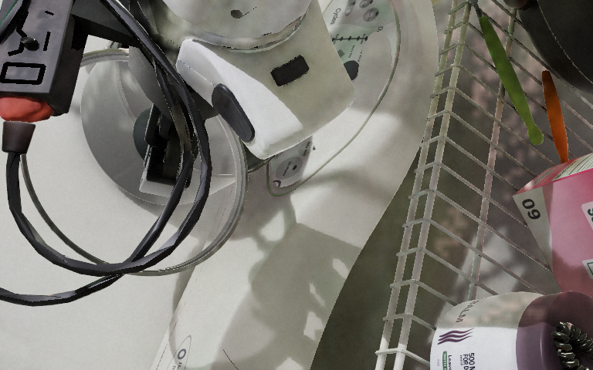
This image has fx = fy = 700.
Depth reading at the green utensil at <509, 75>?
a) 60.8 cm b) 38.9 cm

a)

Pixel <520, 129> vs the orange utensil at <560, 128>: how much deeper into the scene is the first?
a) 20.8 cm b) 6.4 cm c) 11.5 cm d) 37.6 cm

d)

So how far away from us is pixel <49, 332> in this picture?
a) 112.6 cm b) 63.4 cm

b)

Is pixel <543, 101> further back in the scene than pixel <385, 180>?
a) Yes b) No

a)

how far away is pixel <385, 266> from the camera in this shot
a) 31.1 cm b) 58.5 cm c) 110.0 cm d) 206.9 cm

c)

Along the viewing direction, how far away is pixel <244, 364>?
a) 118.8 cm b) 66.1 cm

b)

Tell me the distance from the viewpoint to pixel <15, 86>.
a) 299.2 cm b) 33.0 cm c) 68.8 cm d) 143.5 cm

b)

